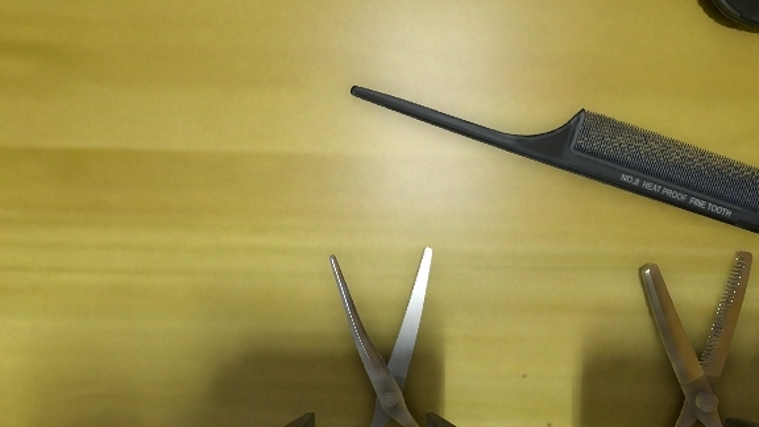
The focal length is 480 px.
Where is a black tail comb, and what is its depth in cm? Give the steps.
Position in the image: (674, 186)
Edges: (558, 168), (576, 113)
Size in pixels = √((576 − 558)² + (168 − 113)²) = 58 px
Real size ≈ 2.5 cm
Distance = focal length × real size ÷ size in pixels = 480 × 2.5 ÷ 58 = 20.7 cm
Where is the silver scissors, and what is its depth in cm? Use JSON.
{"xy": [385, 378], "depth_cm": 22.8}
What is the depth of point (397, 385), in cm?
23.0
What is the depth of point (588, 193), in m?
0.220
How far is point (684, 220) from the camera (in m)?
0.222
